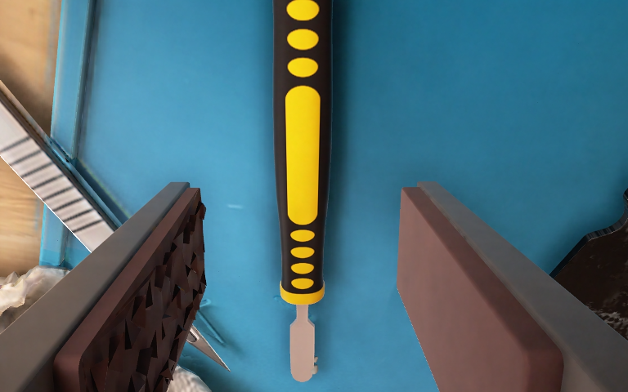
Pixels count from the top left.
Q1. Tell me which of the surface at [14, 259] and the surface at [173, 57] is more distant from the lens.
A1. surface at [14, 259]

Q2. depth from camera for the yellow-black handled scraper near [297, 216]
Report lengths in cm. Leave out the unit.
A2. 11.3

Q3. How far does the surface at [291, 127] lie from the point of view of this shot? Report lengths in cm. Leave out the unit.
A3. 10.0

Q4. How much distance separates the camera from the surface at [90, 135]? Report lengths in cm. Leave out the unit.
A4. 10.9

